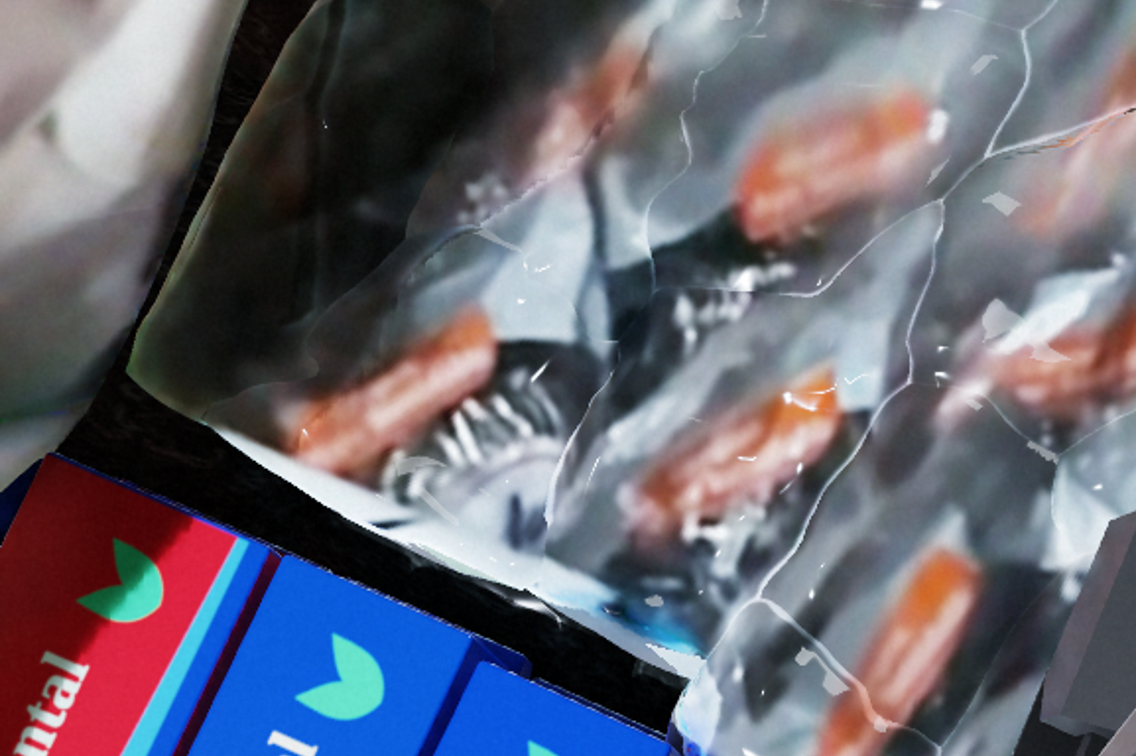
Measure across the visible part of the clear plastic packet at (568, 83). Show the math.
Physical size ≈ 3.3 cm
Edge pixels: (494, 53), (683, 130)
Size in the image = sqrt((683 - 494)^2 + (130 - 53)^2) = 204 px
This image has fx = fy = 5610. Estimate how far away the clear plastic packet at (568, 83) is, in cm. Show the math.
Depth = focal length * physical size / size in the image = 5610 * 3.3 / 204 = 90.8 cm
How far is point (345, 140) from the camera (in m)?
0.916
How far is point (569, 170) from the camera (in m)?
0.920
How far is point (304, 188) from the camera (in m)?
0.919
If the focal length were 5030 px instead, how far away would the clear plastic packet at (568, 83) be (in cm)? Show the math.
Depth = focal length * physical size / size in the image = 5030 * 3.3 / 204 = 81.4 cm
